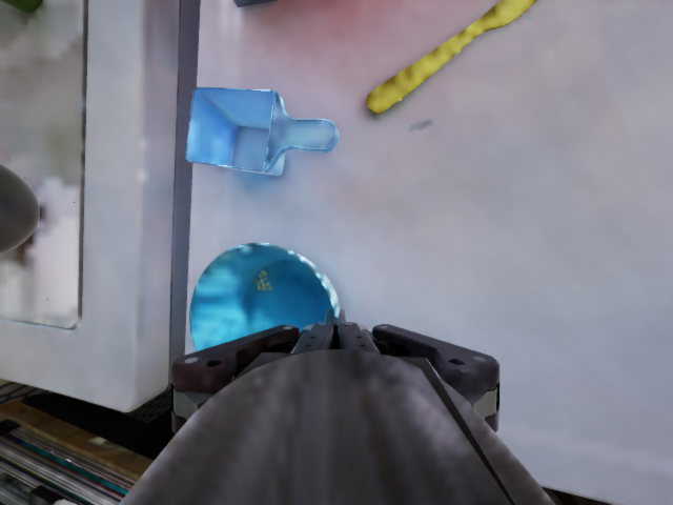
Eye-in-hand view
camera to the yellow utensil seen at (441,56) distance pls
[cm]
19.7

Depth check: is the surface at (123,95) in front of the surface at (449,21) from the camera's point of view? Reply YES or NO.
NO.

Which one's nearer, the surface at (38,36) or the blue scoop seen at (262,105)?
blue scoop seen at (262,105)

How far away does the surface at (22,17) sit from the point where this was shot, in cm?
30.9

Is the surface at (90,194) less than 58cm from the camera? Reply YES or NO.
YES.

